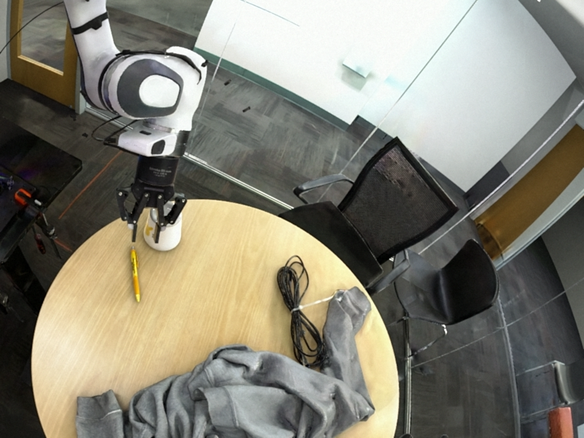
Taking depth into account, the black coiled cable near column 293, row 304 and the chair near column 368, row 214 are 88 centimeters apart.
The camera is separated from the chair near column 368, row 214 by 145 centimeters.
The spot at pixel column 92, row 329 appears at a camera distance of 46 centimeters.
